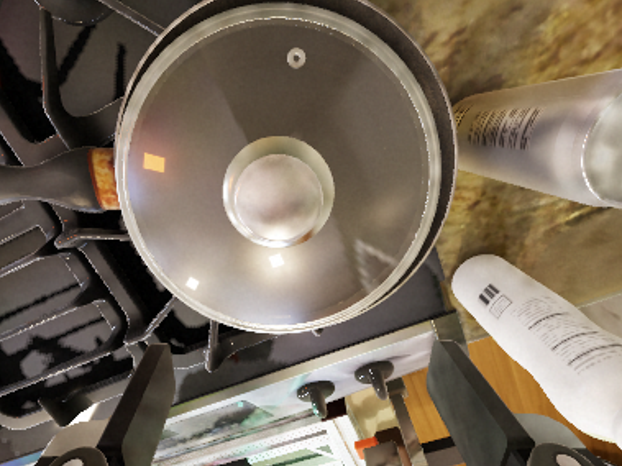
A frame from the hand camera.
Q1. How far away does the stove knob near (x=327, y=388) sit from the point where this was shot, in metres? Roughly is fine.
A1. 0.38

Q2. How far away does the glass lid near (x=289, y=130) sit from the point where this was shot, in metres? Roughly is fine.
A2. 0.18

Q3. How far away does the white bottle near (x=527, y=315) sit from the point where this was shot, in metres? Roughly is fine.
A3. 0.23

